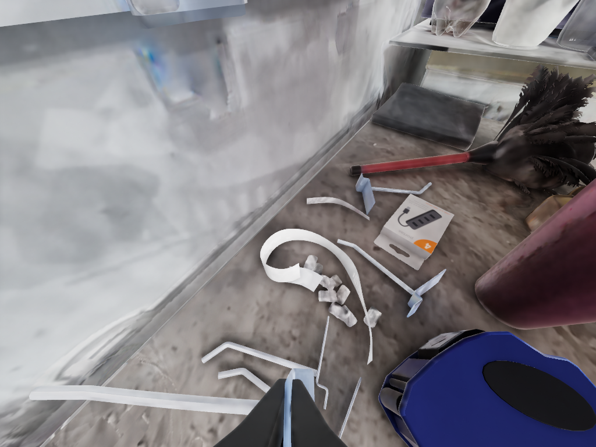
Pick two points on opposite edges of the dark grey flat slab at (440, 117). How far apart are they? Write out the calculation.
Physical size ≈ 18.7 cm
Edge pixels: (387, 101), (477, 128)
Size in pixels = √((477 − 387)² + (128 − 101)²) = 94 px
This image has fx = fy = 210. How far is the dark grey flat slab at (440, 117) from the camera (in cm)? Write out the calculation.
Depth = focal length × physical size ÷ size in pixels = 210 × 18.7 ÷ 94 = 41.8 cm
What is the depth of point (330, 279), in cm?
21.8
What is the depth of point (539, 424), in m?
0.118
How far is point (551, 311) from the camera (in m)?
0.156
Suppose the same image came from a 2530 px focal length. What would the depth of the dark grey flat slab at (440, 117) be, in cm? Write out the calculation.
Depth = focal length × physical size ÷ size in pixels = 2530 × 18.7 ÷ 94 = 503.3 cm
